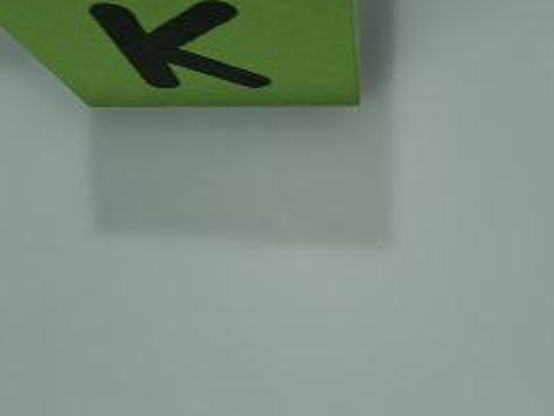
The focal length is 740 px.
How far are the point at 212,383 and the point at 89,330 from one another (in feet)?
0.076

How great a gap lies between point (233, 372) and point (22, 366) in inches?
1.43

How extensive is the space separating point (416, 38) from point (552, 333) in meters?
0.055

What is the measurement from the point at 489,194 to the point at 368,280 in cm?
2.5

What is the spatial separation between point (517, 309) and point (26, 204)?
8.6cm

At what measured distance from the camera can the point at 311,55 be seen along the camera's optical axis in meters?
0.109

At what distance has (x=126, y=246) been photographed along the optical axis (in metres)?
0.130

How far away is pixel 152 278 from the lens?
12.8 cm

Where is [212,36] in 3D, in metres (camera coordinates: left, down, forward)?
(0.009, -0.024, 0.104)

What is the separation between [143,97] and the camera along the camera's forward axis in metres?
0.130

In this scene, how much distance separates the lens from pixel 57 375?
0.127 meters

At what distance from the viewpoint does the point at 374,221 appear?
12.5 centimetres

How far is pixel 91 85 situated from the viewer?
0.125m

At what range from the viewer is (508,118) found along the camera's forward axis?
0.412 feet

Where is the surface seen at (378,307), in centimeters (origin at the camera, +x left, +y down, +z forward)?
(-1.7, 1.6, 12.2)

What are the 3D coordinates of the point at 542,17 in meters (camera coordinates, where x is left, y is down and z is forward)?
(-0.047, -0.034, 0.129)

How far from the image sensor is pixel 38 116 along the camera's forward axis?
138 millimetres
